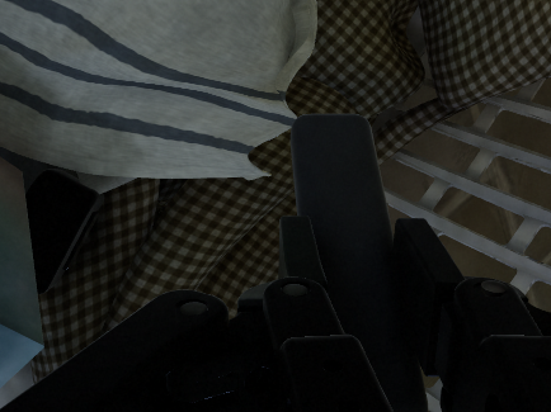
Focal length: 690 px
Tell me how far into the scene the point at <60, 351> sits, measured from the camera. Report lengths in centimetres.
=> The camera is 36.6 centimetres from the point at <60, 351>.
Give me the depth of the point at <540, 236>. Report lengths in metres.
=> 0.694 metres.
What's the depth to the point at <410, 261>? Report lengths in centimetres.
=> The depth is 15.2 centimetres.
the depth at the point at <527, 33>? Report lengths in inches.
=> Somewhere near 16.4 inches.
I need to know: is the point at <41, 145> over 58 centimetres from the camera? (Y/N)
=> N
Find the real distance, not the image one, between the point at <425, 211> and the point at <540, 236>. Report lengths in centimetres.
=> Around 30.4 centimetres, point to point.
